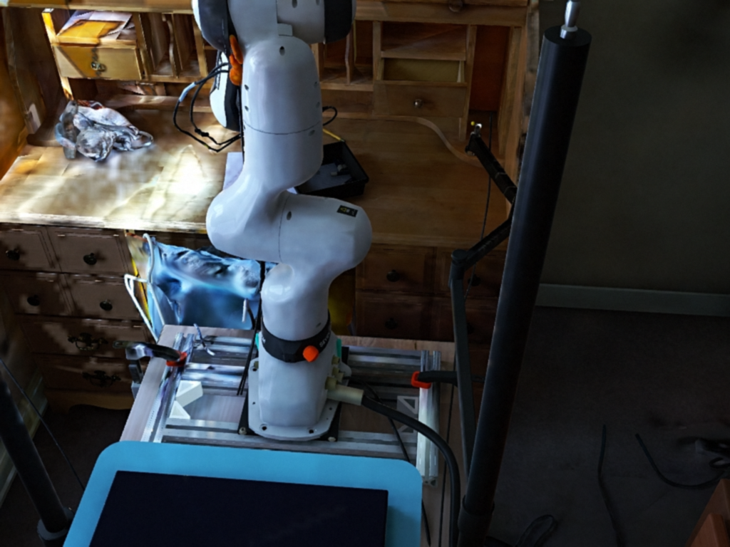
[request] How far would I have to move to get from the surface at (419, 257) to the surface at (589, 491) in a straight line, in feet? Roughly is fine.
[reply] roughly 3 ft
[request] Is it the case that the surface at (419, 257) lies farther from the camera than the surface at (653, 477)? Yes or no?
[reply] no
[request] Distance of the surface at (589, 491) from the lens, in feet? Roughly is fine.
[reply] It's roughly 7 ft from the lens.
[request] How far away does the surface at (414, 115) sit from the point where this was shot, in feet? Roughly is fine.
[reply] Looks like 6 ft.
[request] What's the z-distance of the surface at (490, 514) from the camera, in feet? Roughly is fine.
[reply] It's 3 ft away.
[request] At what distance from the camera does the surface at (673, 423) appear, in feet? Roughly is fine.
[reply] I'd say 8 ft.
